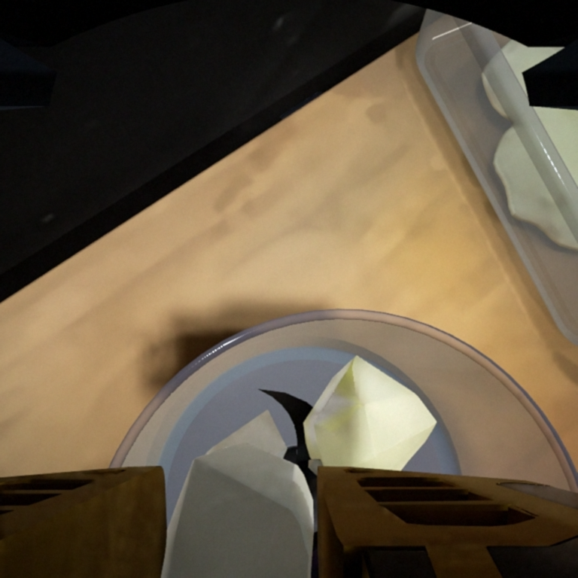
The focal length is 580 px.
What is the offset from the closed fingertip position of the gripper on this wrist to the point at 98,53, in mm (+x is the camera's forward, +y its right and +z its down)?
(63, -44, -98)

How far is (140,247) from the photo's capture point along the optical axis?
0.217m

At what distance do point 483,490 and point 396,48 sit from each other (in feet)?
0.716

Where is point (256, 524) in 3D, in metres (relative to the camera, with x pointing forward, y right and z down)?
(0.088, -0.005, 0.036)

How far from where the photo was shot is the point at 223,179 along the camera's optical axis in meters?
0.224

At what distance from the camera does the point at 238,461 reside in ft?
0.340

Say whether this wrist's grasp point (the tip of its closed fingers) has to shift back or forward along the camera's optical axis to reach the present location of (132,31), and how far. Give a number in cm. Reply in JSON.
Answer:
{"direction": "forward", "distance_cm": 6.4}

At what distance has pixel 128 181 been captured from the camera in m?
0.231

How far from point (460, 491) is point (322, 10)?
19.5cm

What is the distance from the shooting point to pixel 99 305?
212 mm

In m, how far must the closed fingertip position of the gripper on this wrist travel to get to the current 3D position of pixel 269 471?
0.008

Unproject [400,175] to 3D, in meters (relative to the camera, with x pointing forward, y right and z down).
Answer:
(0.231, 0.044, -0.045)

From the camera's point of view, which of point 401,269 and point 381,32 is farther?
point 381,32

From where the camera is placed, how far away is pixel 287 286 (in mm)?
219

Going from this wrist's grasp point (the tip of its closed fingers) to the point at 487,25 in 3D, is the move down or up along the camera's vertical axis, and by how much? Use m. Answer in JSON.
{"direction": "up", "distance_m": 0.041}

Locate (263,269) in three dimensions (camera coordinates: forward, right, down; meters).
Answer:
(0.219, -0.010, -0.008)

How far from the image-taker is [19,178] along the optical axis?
184mm

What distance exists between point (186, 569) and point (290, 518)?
18 mm

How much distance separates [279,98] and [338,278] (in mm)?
88

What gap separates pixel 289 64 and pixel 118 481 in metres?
0.198

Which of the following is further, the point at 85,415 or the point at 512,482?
the point at 85,415

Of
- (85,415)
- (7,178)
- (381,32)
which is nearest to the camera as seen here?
(7,178)

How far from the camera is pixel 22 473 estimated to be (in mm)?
200

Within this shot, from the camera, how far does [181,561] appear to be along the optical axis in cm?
9.0

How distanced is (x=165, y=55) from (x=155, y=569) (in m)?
0.145

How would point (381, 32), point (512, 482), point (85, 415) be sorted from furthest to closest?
point (381, 32) > point (85, 415) > point (512, 482)
